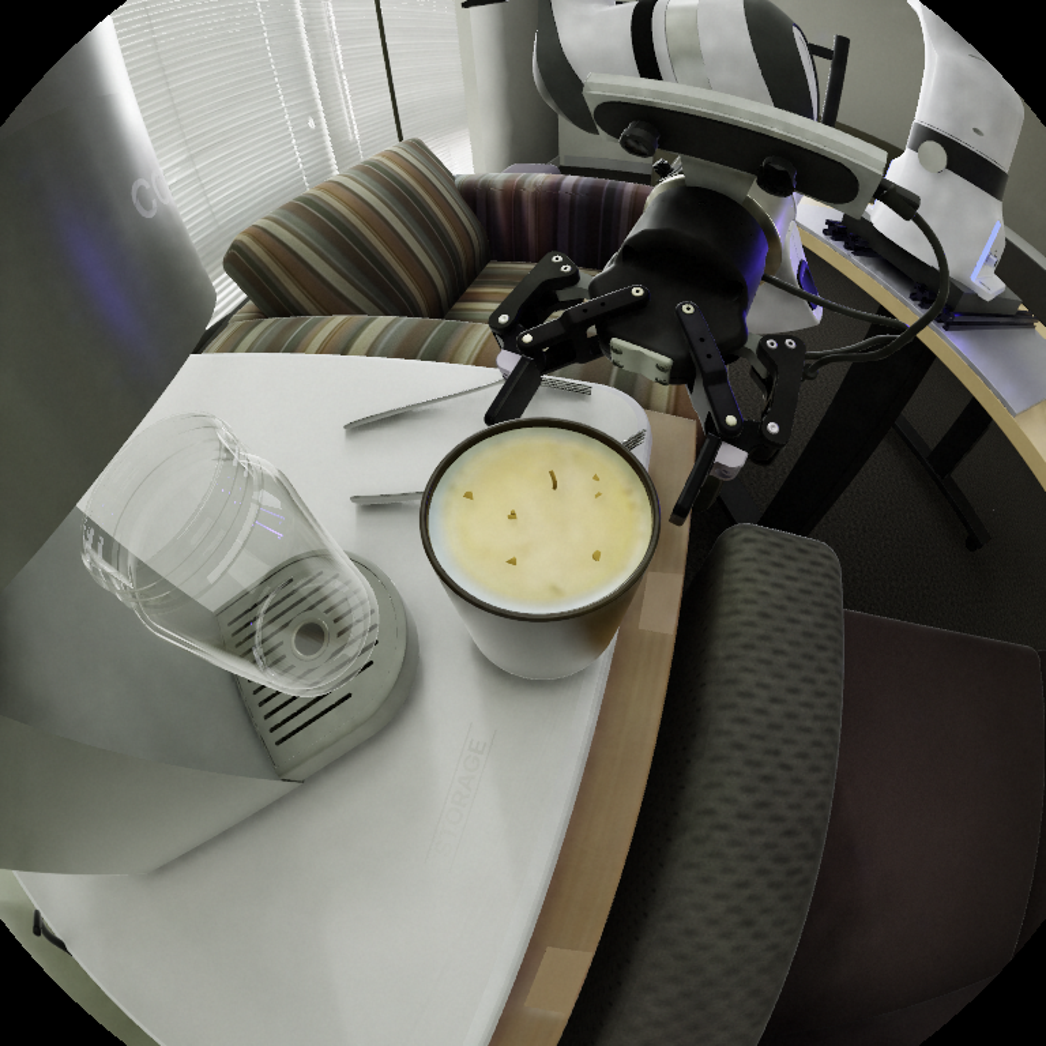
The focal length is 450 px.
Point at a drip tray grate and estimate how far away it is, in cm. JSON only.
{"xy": [266, 725], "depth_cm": 18.7}
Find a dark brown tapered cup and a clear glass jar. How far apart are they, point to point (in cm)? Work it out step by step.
Dark brown tapered cup: pixel (510, 553), depth ≈ 15.9 cm
Clear glass jar: pixel (207, 507), depth ≈ 10.1 cm
Difference across the image ≈ 8.2 cm
Depth difference = 15.9 - 10.1 = 5.8 cm
Total distance = √(difference across the image² + depth difference²) = √(8.2² + 5.8²) = 10.0 cm
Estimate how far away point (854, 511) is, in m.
1.01
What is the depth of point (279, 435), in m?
0.33
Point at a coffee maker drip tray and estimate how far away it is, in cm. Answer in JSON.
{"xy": [300, 763], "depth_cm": 17.7}
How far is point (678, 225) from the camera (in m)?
0.17
